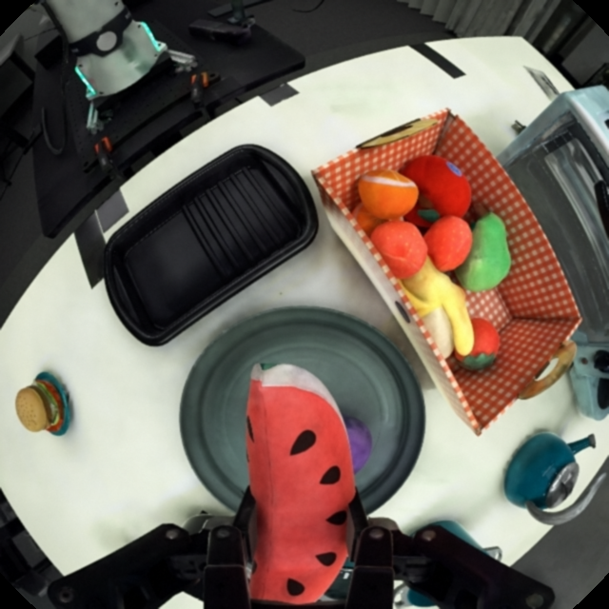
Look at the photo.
Relative to the camera, is the watermelon toy at x=305, y=470 farther off than the plush pear at x=482, y=257? Nope
Can you tell how far the plush orange at x=393, y=189 is from the camera? Roughly is fine. 21 cm
What depth would a depth sensor at the camera report for the teal kettle at x=540, y=458? Roughly is fine. 23 cm
Estimate the distance that separates the watermelon toy at x=305, y=470 and the black baking tray at x=192, y=267. Roughly is fine. 26 cm
What's the as-the-crow-flies distance from the teal kettle at x=540, y=458 to the plush pear at x=482, y=257? Roughly is fine. 28 cm
What's the z-distance of the toy hamburger at x=45, y=399 from the camera? Roughly is fine. 25 cm
Could you estimate how far the surface at x=154, y=212 is from the camera? Roughly is fine. 28 cm
